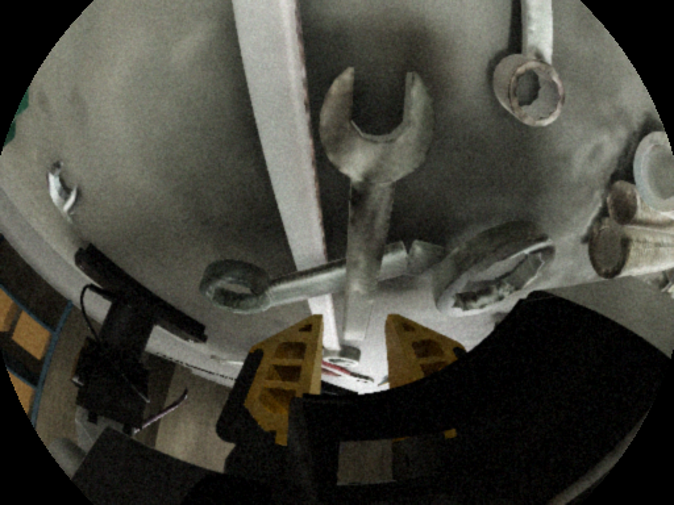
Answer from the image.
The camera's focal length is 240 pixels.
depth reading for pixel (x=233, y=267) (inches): 3.9
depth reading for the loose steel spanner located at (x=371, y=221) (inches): 3.0
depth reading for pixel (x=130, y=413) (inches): 5.4
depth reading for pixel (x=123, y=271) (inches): 7.5
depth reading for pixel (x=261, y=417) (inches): 2.2
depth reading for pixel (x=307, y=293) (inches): 4.6
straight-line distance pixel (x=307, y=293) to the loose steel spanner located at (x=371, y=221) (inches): 2.2
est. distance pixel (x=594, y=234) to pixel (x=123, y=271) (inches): 15.2
